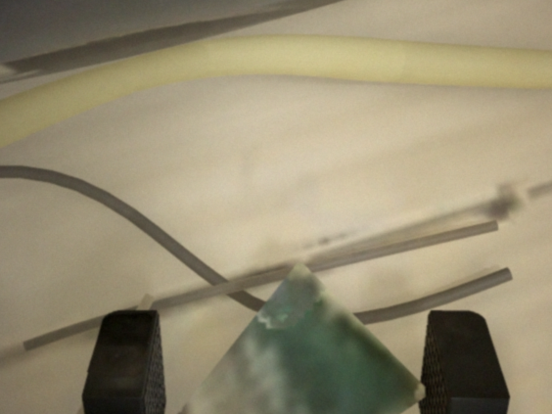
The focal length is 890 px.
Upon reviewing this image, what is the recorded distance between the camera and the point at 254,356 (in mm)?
131

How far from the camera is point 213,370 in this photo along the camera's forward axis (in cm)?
13.0

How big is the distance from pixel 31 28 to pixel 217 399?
0.059 meters

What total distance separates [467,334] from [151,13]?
0.209 ft

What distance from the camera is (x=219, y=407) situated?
0.424 ft

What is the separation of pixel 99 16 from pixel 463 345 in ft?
0.221

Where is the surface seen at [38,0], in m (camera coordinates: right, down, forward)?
(-0.031, -0.027, 0.115)

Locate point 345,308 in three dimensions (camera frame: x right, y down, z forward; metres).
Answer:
(0.010, 0.015, 0.133)

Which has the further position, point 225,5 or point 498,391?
point 225,5

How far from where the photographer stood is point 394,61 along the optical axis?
0.486 feet

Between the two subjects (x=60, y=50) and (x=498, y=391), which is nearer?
(x=498, y=391)

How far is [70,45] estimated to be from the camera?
0.443 ft

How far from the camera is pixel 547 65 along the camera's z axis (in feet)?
0.529

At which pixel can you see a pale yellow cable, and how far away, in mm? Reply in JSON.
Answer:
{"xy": [31, 108], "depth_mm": 118}

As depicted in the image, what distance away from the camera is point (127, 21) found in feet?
0.423

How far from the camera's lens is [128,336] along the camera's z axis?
123 millimetres
